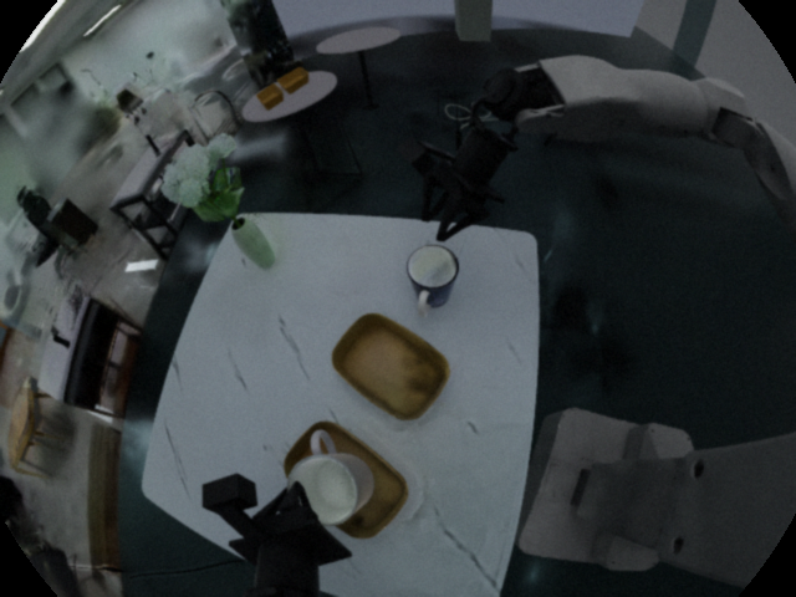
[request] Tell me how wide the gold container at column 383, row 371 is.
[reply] about 12.2 cm
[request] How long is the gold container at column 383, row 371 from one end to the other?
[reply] about 17.5 cm
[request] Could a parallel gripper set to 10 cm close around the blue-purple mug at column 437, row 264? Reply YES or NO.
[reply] YES
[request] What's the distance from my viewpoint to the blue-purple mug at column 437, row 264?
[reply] about 50.9 cm
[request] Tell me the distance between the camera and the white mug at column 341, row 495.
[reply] about 35.7 cm
